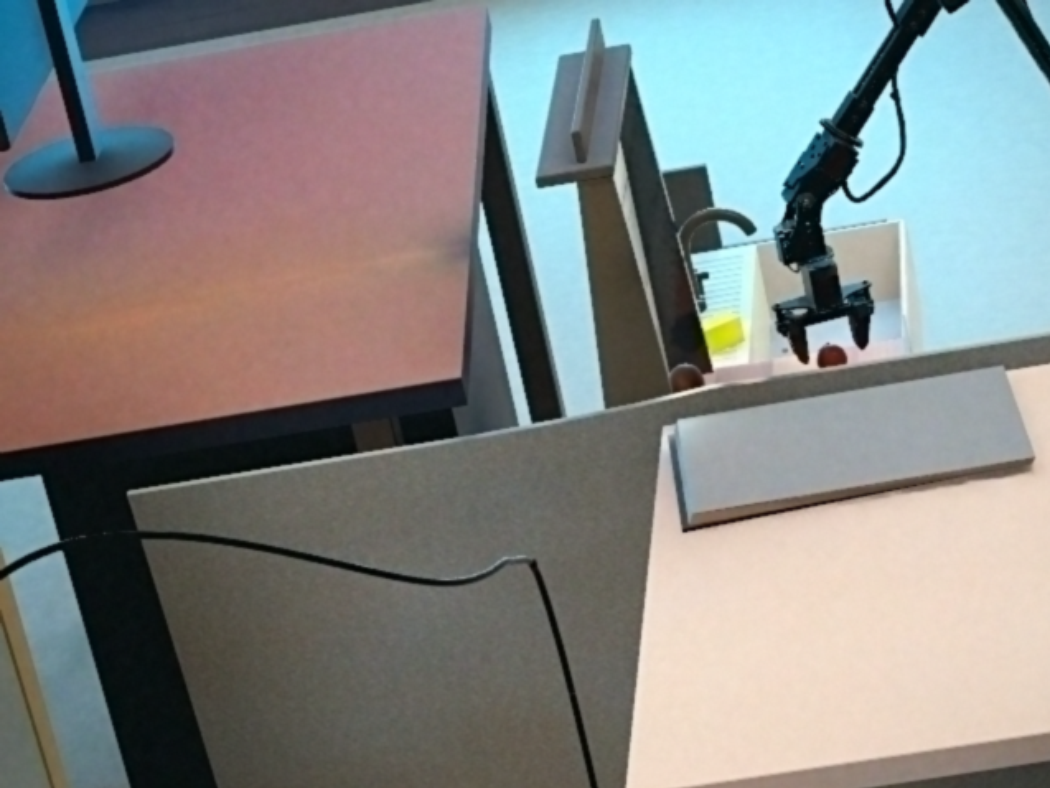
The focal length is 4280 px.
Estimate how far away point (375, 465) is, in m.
3.977
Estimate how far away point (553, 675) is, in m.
4.094
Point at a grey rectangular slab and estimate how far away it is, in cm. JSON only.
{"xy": [703, 449], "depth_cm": 382.0}
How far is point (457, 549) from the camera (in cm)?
402.3
